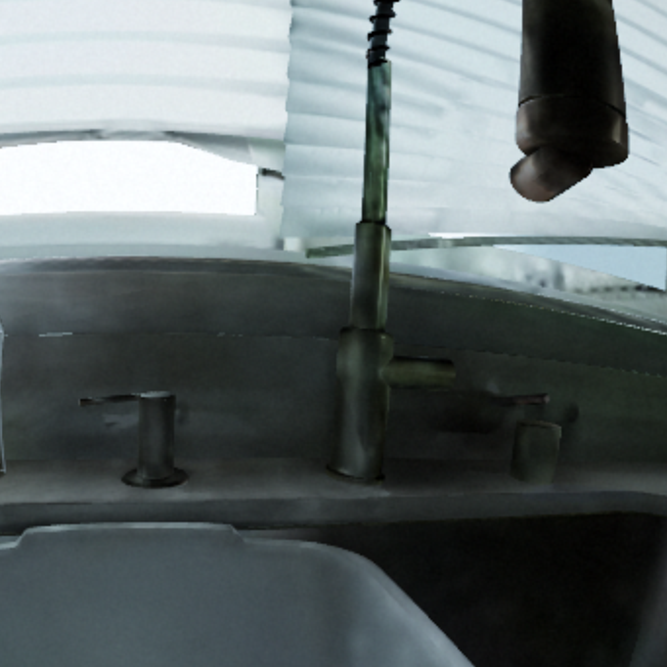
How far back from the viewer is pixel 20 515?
0.318m

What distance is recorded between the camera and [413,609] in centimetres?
27.4

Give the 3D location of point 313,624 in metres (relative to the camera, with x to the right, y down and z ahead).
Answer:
(-0.010, 0.189, 0.342)

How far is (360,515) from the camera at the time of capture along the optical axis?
0.394 meters

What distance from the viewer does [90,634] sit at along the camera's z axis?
30.4cm

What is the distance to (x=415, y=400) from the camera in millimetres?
536

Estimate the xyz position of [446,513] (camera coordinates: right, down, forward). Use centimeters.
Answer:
(8.8, 13.3, 41.7)

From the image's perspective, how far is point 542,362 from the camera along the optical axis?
57.9cm

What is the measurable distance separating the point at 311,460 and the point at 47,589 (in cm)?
25.6

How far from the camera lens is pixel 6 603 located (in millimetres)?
290

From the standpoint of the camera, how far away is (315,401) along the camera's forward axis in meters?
0.507

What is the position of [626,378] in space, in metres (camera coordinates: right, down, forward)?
(0.342, 0.034, 0.618)

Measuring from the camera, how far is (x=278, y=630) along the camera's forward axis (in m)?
0.341

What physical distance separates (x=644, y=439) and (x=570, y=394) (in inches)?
5.60

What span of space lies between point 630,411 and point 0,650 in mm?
672
